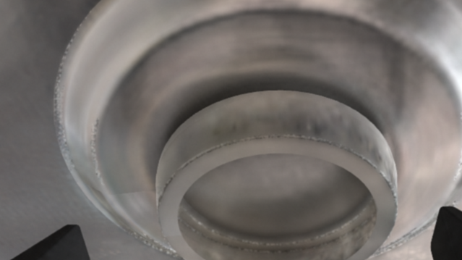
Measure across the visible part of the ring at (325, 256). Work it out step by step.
Actual span: about 5.8 cm
Opposite edges: (156, 188), (396, 188)
Span in the image = 396 - 156 = 240 px
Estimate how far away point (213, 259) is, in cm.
13.8
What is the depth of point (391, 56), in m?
0.101
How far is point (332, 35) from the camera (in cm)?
9.8
